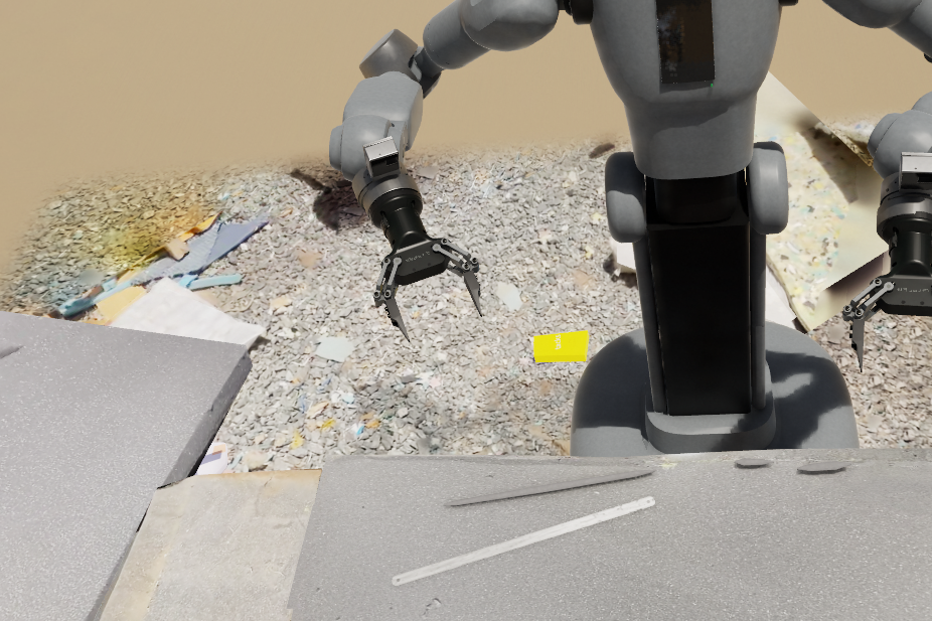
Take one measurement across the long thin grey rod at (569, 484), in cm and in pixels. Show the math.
Actual size ~ 24.8 cm
Endpoints: (443, 505), (656, 470)
Size in pixels = sqrt((656 - 443)**2 + (505 - 470)**2) = 216 px
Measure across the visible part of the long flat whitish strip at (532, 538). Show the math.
Actual size ~ 30.5 cm
Endpoints: (392, 582), (654, 500)
Size in pixels = sqrt((654 - 392)**2 + (582 - 500)**2) = 275 px
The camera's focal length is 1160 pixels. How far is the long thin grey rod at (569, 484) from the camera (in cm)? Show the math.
Distance from the camera = focal length * actual size / size in pixels = 1160 * 24.8 / 216 = 133.2 cm
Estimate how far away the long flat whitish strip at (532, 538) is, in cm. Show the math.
Distance from the camera = focal length * actual size / size in pixels = 1160 * 30.5 / 275 = 128.7 cm
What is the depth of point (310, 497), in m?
1.384
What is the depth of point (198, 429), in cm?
181.8
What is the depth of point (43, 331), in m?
2.054
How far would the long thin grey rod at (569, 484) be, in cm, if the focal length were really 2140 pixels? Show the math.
Distance from the camera = focal length * actual size / size in pixels = 2140 * 24.8 / 216 = 245.7 cm
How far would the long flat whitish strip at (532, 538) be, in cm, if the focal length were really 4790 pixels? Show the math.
Distance from the camera = focal length * actual size / size in pixels = 4790 * 30.5 / 275 = 531.3 cm
